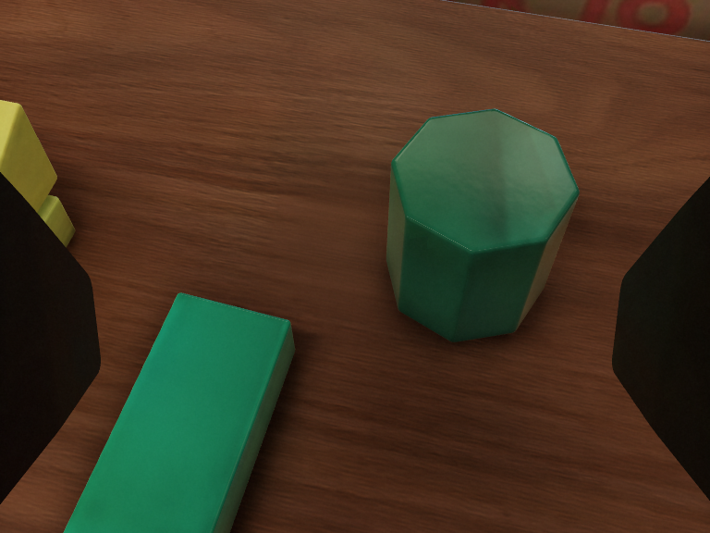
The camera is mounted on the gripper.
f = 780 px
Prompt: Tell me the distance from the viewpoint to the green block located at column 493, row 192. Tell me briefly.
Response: Somewhere near 165 millimeters.

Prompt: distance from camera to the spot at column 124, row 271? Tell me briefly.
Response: I'd estimate 202 millimeters.

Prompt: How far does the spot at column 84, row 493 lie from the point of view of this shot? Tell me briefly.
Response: I'd say 155 millimeters.

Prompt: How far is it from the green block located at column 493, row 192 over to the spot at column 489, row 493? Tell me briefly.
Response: Close to 66 millimeters.

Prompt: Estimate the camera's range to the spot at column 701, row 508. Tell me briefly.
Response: Around 169 millimeters.

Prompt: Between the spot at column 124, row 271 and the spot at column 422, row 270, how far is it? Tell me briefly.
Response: My estimate is 80 millimeters.

